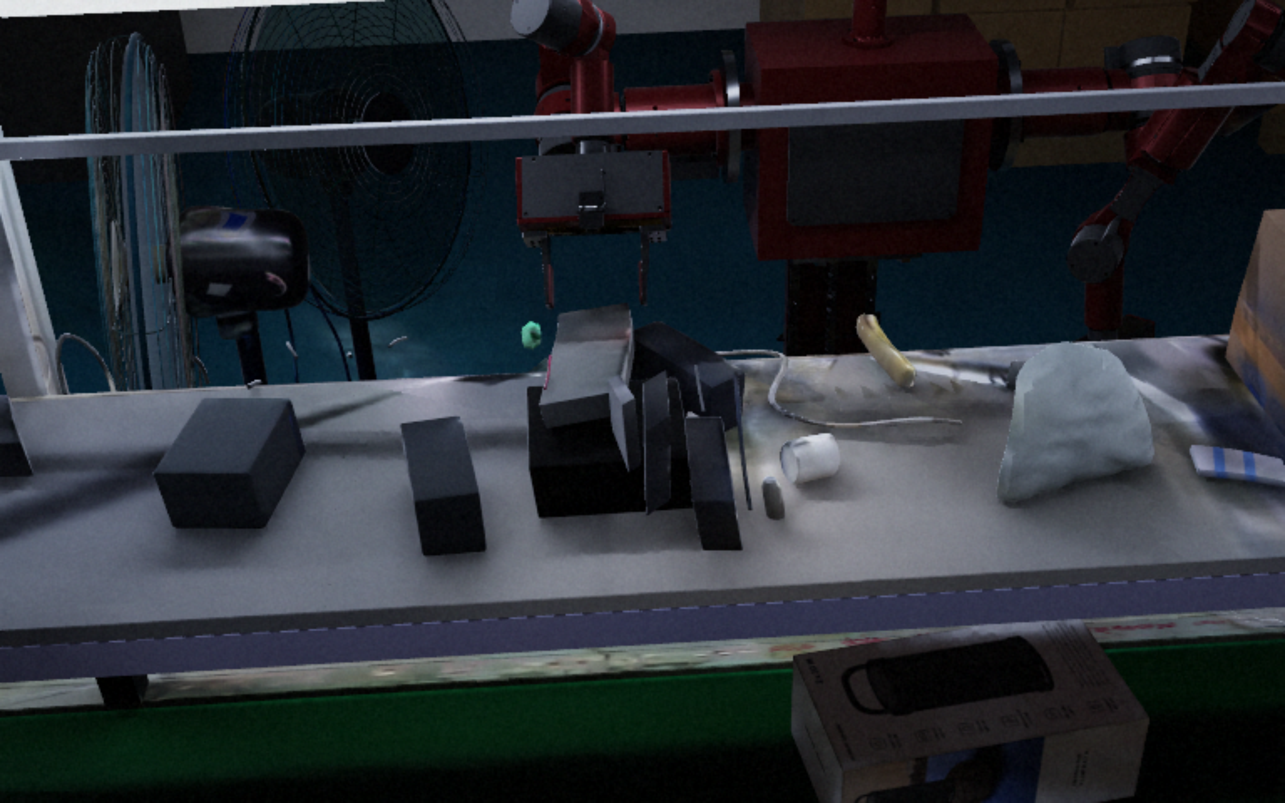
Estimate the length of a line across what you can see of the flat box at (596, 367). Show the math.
True size: about 8.0 cm
Opposite edges: (552, 357), (630, 375)
Size in the image = sqrt((630 - 552)^2 + (375 - 357)^2) = 80 px
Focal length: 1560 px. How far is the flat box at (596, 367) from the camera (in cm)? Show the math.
Depth = focal length * true size / size in the image = 1560 * 8.0 / 80 = 156.0 cm
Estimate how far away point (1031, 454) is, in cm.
143.6
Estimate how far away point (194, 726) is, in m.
1.929
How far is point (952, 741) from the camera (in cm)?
169.6
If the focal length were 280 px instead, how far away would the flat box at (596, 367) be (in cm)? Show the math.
Depth = focal length * true size / size in the image = 280 * 8.0 / 80 = 28.0 cm
